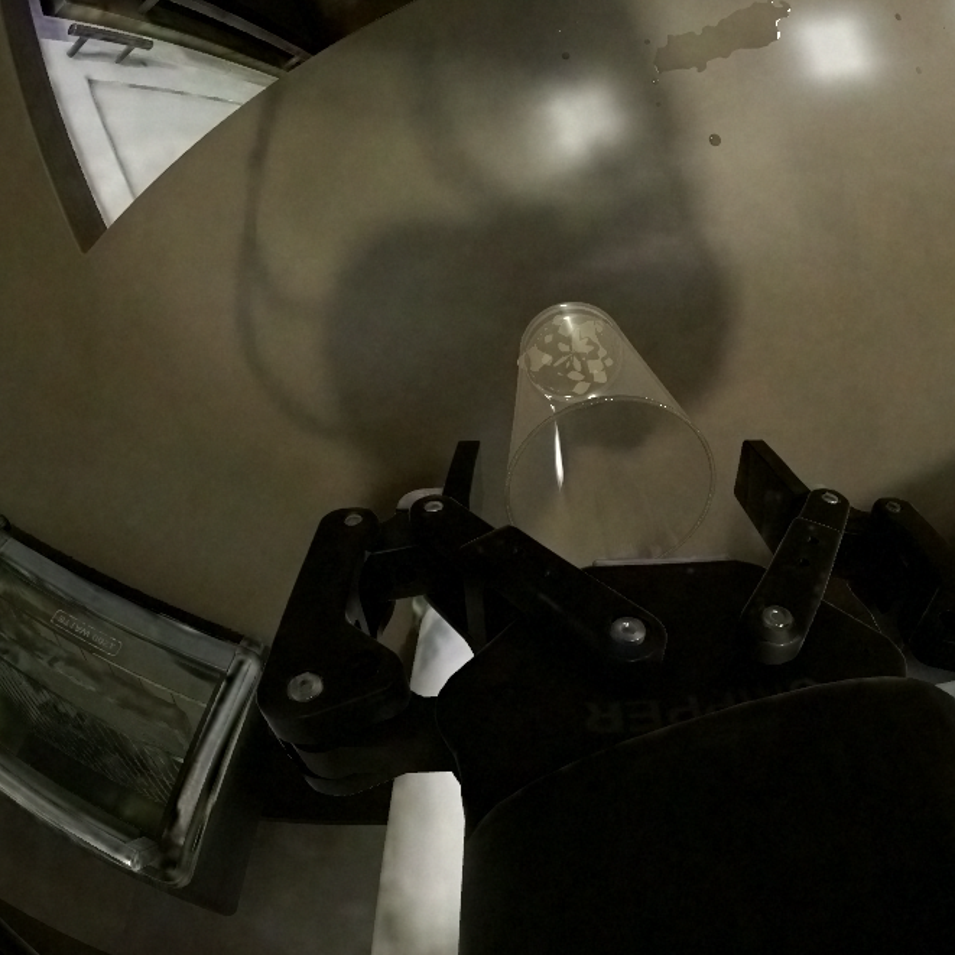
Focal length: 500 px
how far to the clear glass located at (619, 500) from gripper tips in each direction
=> Head 12 millimeters to the right, 43 millimeters down and 34 millimeters forward.
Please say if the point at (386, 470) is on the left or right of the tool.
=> Left.
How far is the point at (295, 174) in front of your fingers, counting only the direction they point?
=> About 141 millimeters.
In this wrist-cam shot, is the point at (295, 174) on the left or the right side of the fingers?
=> Left, judging by the image.
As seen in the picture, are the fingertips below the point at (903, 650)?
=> No.
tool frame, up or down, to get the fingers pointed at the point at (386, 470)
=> To aim directly at the point at (386, 470), the end effector must shift, in its own frame, down.
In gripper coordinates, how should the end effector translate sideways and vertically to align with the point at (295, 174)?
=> The sideways and vertical offset from the gripper's axis to the point at (295, 174) is 166 millimeters to the left and 113 millimeters up.
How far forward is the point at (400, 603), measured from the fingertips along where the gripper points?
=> Roughly 158 millimeters ahead of the tips.
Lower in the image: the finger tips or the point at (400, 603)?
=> In the image, the point at (400, 603) appears lower than the finger tips.
